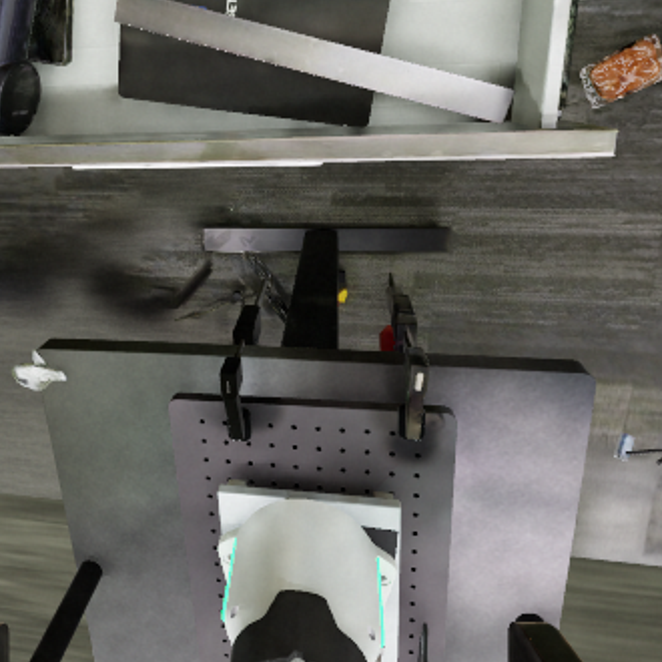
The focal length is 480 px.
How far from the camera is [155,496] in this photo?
2.055ft

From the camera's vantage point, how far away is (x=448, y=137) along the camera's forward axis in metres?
0.314

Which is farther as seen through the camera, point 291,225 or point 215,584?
point 291,225

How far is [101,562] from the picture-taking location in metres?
0.686

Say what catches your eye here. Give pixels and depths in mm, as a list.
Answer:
- metal strip [199,19]: 300 mm

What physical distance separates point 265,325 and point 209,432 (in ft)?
2.773

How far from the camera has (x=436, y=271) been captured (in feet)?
4.277

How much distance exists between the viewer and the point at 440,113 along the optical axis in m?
0.374

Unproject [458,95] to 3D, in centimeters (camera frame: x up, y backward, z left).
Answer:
(18.0, -34.5, -9.3)

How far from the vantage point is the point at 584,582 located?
179.0 centimetres

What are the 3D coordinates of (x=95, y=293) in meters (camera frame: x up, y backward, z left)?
(0.123, -1.350, 0.711)

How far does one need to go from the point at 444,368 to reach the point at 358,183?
779 millimetres

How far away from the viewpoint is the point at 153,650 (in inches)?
29.89

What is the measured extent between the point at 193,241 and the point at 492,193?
0.779 m

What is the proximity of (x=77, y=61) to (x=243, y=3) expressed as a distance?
166 millimetres

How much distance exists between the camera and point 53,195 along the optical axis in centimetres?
120.0
